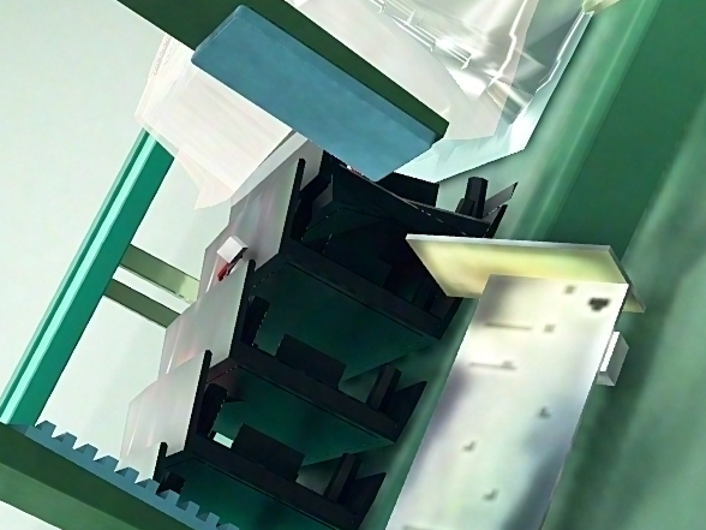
Between point (694, 289) and point (317, 458), the one closer to the camera is point (694, 289).
Of point (558, 252) and point (177, 343), nearest the camera position is point (558, 252).
Looking through the camera, the white panel @ (458, 507) is about 11.1 inches away.
From the lens, point (201, 446) is about 12.4 inches away.
The distance separating the white panel @ (458, 507) and point (201, 446) is roughly 2.4 inches.
The distance from point (694, 289) to point (177, 343) is 5.8 inches.
